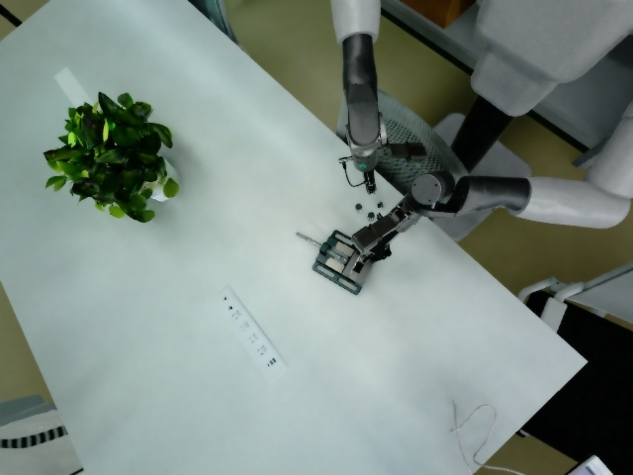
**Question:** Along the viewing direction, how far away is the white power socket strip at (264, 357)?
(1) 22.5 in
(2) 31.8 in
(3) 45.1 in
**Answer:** 2

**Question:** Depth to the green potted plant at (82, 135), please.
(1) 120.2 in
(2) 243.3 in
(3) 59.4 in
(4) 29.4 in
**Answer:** 4

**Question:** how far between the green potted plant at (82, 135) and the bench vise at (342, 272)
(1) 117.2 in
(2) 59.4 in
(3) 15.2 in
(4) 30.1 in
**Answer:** 4

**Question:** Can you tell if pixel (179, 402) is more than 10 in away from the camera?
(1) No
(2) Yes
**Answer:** 2

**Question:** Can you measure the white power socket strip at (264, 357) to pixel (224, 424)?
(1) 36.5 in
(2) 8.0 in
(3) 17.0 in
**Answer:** 2

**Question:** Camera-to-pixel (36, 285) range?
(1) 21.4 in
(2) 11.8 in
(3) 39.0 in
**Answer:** 3

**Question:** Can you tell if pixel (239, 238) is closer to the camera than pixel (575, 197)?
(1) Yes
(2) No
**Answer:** 2

